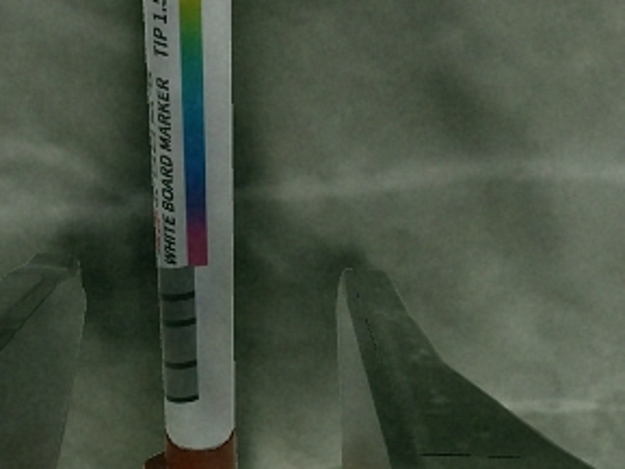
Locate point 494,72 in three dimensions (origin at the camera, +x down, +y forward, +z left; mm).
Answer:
(-21, 139, -24)

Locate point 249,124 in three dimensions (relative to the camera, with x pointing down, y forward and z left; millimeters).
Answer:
(-15, 143, 8)

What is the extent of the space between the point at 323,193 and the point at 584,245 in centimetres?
3.9

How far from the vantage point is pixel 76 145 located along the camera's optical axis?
0.477ft

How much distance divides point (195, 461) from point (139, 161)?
4.7cm

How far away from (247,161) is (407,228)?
0.025 metres

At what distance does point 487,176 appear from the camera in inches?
5.81

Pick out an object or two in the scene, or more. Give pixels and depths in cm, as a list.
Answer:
- white whiteboard marker (202, 96): 13.0 cm

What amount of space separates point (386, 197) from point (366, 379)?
1.86 inches

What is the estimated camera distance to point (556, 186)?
0.487 feet

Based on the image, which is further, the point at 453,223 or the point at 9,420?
the point at 453,223

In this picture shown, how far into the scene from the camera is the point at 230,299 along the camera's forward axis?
15.1 centimetres

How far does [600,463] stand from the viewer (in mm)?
179

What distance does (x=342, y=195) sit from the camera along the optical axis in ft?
0.491

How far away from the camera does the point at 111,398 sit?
0.562 ft

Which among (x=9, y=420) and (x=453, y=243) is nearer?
(x=9, y=420)

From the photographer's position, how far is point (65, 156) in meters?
0.146
